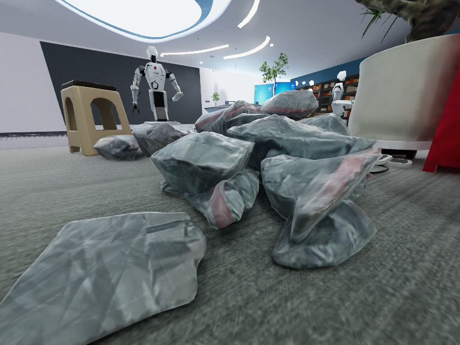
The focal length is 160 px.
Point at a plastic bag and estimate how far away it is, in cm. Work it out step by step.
Position in the image: (350, 228)
Opposite edges: (272, 251), (371, 222)
Span in pixels = sqrt((371 - 272)**2 + (251 - 222)**2) = 103 px
Actual span ~ 15.3 cm
Depth = focal length * actual span / span in pixels = 160 * 15.3 / 103 = 23.8 cm
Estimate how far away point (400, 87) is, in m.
0.694
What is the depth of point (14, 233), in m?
0.298
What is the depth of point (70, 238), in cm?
25.8
